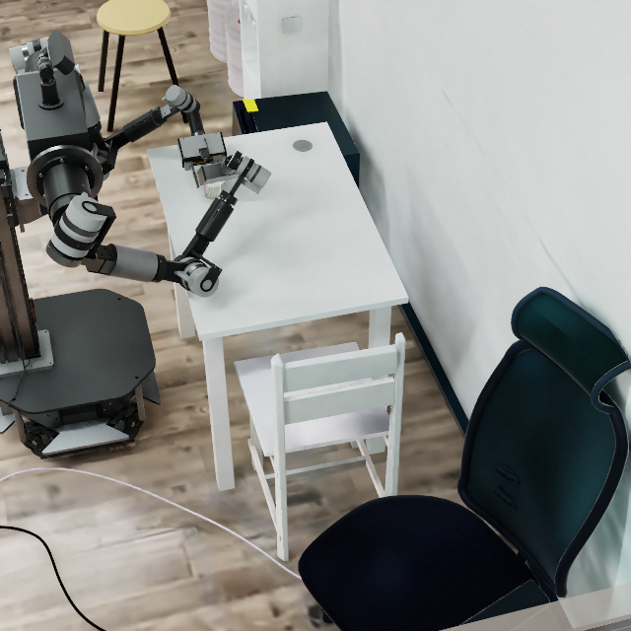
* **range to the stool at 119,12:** 5.48m
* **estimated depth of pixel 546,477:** 3.32m
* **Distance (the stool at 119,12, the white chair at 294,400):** 2.60m
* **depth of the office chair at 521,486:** 3.41m
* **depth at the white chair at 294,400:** 3.49m
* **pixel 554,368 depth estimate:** 3.26m
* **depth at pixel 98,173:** 3.53m
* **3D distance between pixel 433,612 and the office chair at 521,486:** 0.40m
